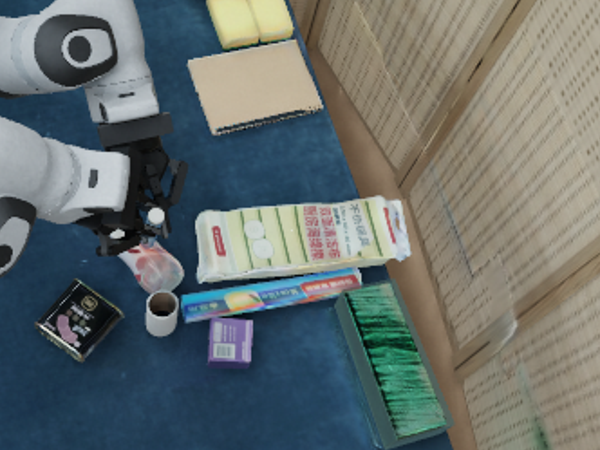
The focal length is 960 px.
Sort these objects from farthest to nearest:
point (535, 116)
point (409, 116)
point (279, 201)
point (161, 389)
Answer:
1. point (409, 116)
2. point (535, 116)
3. point (279, 201)
4. point (161, 389)

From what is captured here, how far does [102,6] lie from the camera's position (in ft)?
4.01

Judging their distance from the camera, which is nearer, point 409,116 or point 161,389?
point 161,389

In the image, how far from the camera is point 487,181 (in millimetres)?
2043

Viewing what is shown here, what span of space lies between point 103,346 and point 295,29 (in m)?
0.69

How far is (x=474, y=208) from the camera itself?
213.0cm

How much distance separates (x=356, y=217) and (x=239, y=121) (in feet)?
0.93

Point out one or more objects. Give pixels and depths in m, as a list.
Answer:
- brown spiral notebook [257,98]: 1.732 m
- purple box [237,351]: 1.516 m
- blue food wrap box [214,308]: 1.541 m

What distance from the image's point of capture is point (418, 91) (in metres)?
2.24

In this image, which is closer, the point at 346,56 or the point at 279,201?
the point at 279,201

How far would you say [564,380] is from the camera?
1.82 meters

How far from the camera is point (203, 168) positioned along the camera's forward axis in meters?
1.68

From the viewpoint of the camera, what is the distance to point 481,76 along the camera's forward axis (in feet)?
6.46

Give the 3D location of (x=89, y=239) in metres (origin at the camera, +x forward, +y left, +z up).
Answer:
(1.598, 0.341, -0.024)

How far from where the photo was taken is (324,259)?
157.3cm

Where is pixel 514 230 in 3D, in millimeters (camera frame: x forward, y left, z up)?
(1969, -447, -11)

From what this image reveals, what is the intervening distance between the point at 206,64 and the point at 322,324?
0.52 meters

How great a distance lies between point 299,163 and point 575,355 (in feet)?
2.07
